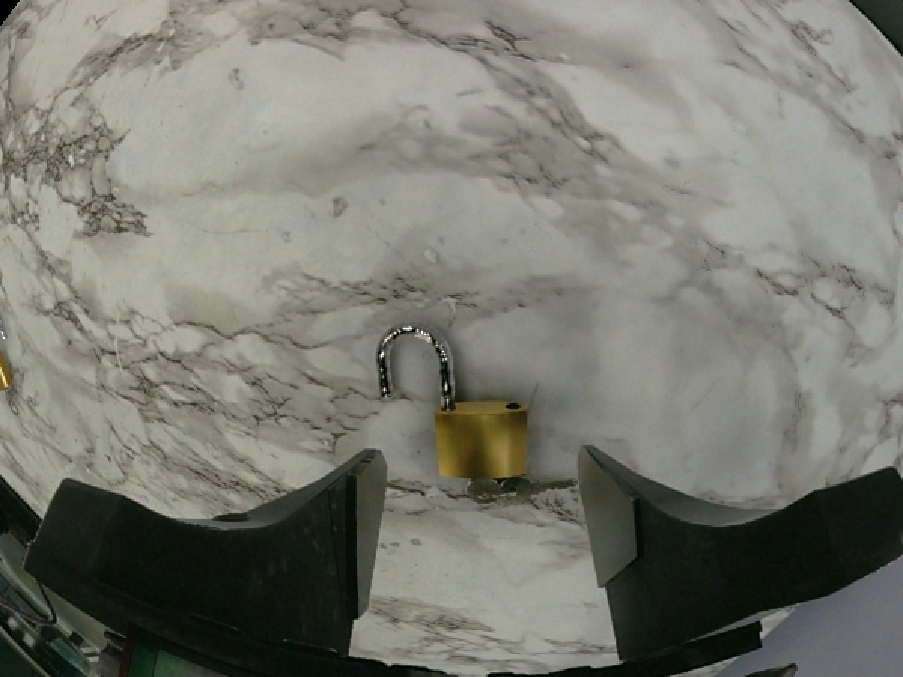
Q: Determine the left-right offset of the brass padlock at x=486, y=431 from the fingertips.
A: 0.004 m right
Q: Sideways move to line up with the spot at pixel x=80, y=375, please.
A: 0.255 m left
Q: How much further along its pointing direction must the tool tip go to reach the level of the keys at x=530, y=486?
A: ~0.006 m
Q: Please report the left/right offset of the keys at x=530, y=486 from the gripper.
A: 0.025 m right
Q: Is the spot at pixel x=616, y=182 positioned to the left or right of the gripper in this frame?
A: right
Q: whats the distance gripper tips -> the spot at pixel x=458, y=446
A: ~0.020 m
Q: How far does the arm still need to advance before the fingertips are even with the brass padlock at x=486, y=431?
A: ~0.012 m
